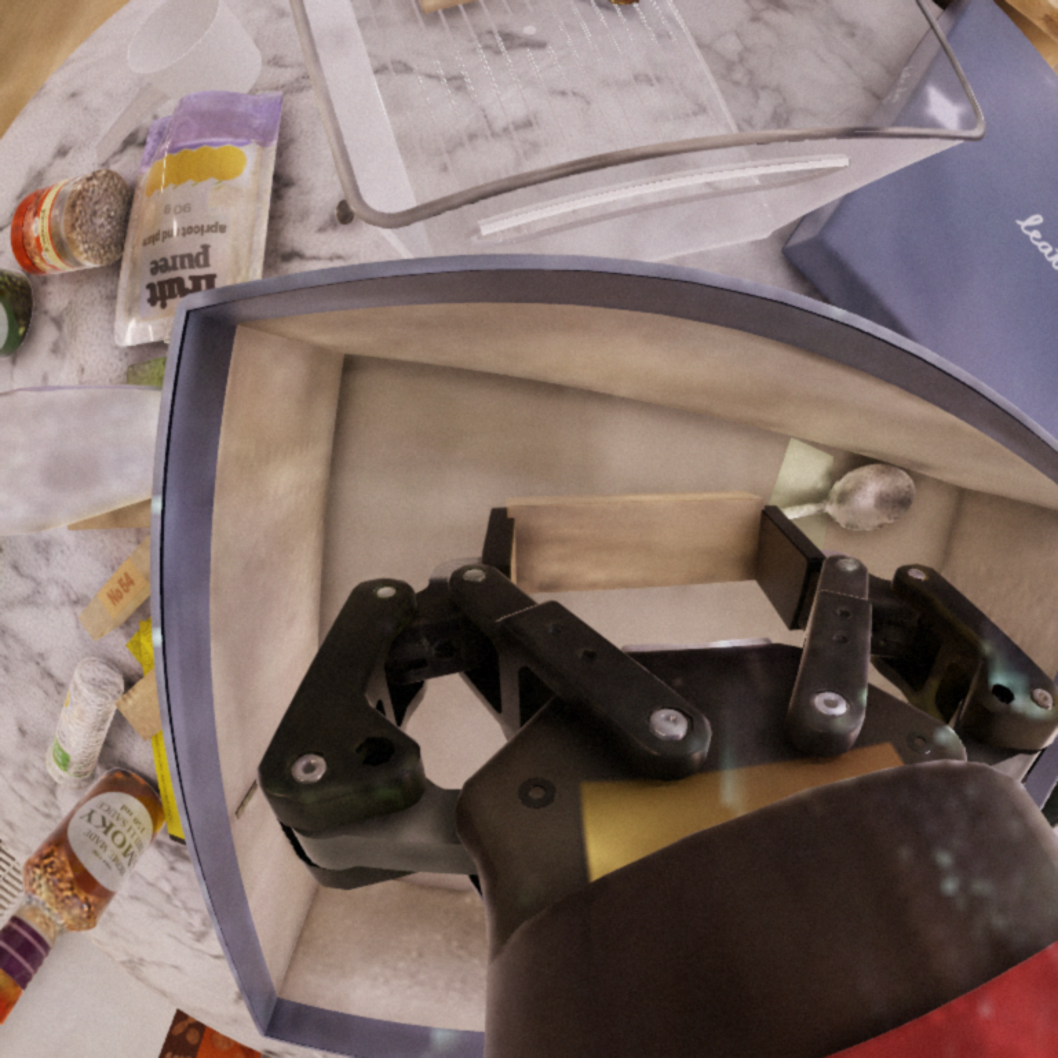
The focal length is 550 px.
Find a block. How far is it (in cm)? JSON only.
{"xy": [593, 544], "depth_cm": 15.1}
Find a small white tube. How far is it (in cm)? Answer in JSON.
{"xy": [97, 674], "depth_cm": 21.5}
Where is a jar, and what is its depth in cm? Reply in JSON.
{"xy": [101, 199], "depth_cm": 15.4}
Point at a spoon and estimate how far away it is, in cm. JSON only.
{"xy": [865, 488], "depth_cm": 21.5}
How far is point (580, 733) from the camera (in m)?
0.076
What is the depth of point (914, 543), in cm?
22.6
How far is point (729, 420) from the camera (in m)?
0.209
